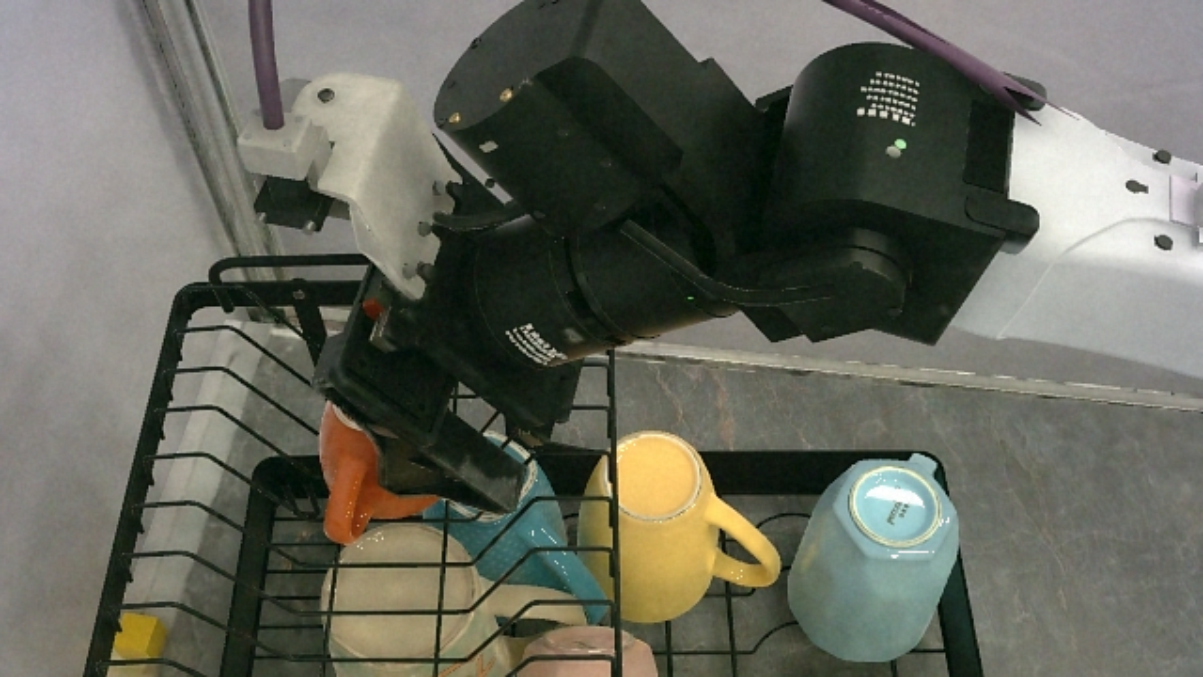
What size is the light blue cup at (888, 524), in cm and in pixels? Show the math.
Real size: about 12.3 cm
Edges: (835, 655), (917, 453)
Size in the image = sqrt((917 - 835)^2 + (655 - 453)^2) = 218 px
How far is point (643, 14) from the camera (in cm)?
37.6
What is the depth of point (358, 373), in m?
0.440
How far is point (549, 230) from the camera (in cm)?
40.6
